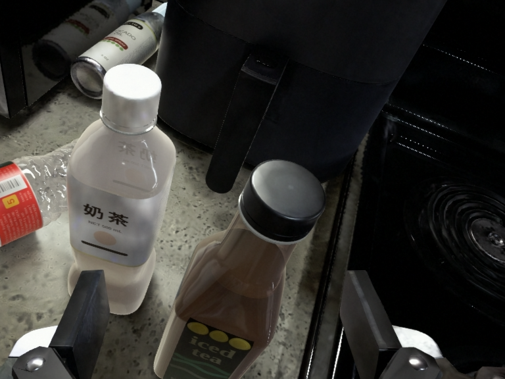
Input: Compute the lateral displacement of the brown tea bottle seen at <233, 286> from the center of the fingertips.
Output: 5 mm right
Input: would 200 mm of forward travel leave the gripper short of the milk tea bottle seen at <119, 236>
True or false?
Output: False
Input: Hey, is the empty clear plastic bottle seen at <26, 202> within 400 mm of your fingertips right now? True or false?
Output: True
Input: Tell me if the milk tea bottle seen at <119, 236> is further right than the fingers. True or false?
Output: False
Input: how far the spot at <289, 284> from gripper fingers
Output: About 271 mm
